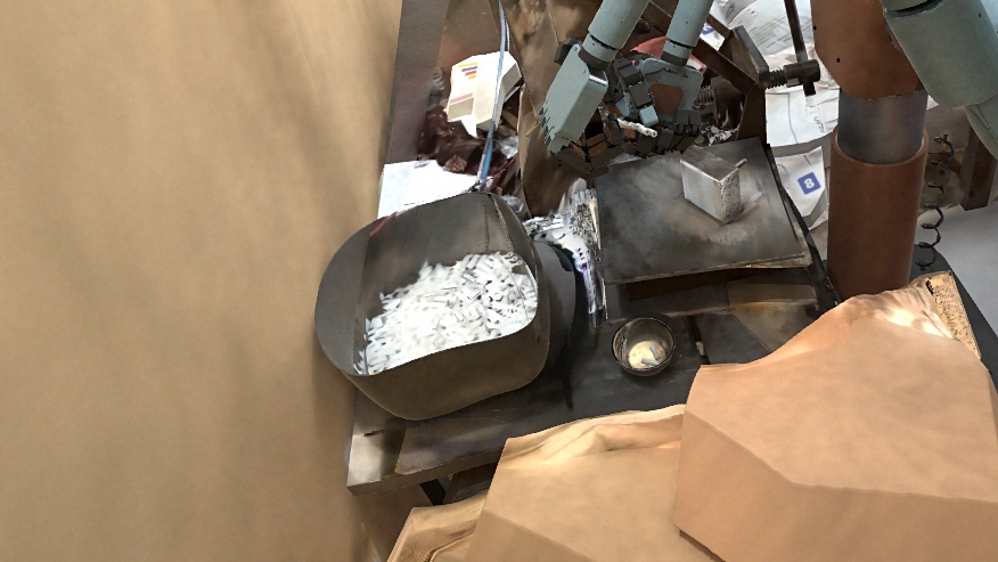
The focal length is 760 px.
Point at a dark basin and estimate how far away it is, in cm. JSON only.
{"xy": [471, 231], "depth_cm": 142.2}
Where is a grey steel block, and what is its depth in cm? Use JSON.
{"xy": [721, 184], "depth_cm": 122.8}
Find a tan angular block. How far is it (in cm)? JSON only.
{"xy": [918, 527], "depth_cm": 71.7}
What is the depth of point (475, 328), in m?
1.32
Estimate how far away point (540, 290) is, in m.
1.20
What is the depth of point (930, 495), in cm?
71.7
